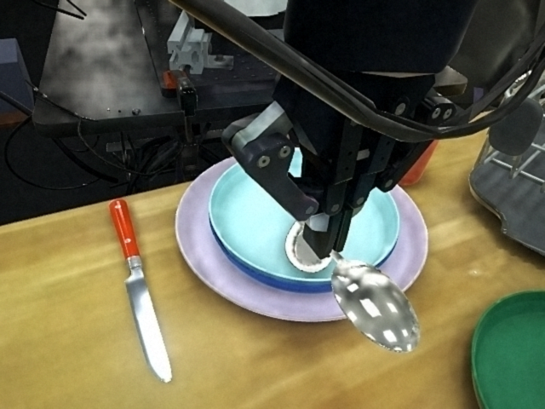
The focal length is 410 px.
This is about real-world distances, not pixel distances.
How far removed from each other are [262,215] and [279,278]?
0.092 meters

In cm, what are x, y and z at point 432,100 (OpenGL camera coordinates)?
(8.1, 5.3, -21.1)

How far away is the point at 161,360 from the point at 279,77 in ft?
0.759

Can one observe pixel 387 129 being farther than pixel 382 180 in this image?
No

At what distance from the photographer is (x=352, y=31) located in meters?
0.141

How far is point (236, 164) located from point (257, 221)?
0.072 meters

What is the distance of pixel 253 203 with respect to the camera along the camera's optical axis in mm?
429

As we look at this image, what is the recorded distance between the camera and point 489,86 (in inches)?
46.16

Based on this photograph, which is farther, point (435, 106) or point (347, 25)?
point (435, 106)

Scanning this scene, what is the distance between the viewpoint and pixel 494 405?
0.293m

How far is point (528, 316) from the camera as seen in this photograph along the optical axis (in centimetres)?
35.3

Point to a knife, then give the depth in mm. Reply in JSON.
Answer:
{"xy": [146, 326], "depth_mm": 326}

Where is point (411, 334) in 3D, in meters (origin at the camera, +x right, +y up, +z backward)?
(0.072, -0.067, -0.213)

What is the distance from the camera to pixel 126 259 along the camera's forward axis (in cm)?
37.3

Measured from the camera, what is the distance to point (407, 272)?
0.375 metres

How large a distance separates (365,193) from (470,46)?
1131 millimetres

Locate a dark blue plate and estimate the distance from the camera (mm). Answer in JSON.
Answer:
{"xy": [294, 288], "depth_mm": 344}

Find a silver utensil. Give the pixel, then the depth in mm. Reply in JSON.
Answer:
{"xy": [365, 294], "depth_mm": 222}

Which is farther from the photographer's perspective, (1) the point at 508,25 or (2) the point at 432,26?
(1) the point at 508,25

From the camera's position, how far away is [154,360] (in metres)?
0.305
